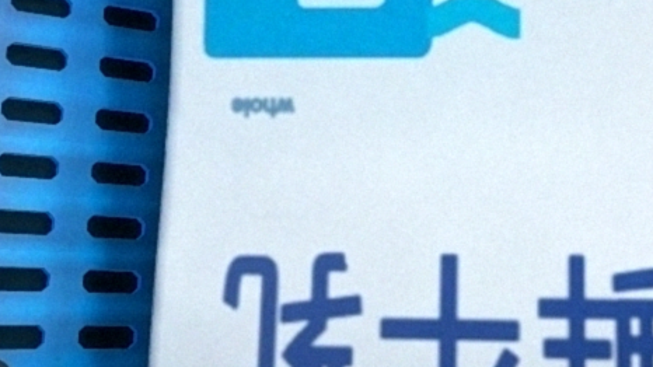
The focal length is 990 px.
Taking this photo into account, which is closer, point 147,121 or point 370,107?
point 370,107

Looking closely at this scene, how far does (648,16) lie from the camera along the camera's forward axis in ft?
0.352

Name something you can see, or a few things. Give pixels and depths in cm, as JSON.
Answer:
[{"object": "white box", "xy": [471, 248], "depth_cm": 10.8}]

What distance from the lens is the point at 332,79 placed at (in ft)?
0.371

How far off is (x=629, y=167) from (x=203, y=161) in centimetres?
4.8

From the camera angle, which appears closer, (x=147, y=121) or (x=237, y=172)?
(x=237, y=172)

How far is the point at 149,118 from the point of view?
0.146 meters

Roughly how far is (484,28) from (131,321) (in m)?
0.066

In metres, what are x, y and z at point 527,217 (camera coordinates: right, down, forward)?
(0.022, 0.004, 0.107)

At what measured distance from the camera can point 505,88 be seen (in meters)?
0.109

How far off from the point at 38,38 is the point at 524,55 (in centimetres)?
6.8

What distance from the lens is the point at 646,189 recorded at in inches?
4.14

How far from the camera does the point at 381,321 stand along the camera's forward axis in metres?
0.109

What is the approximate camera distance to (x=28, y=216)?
142mm

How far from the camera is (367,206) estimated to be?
111 mm

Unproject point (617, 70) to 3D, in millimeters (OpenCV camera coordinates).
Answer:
(32, -13, 107)
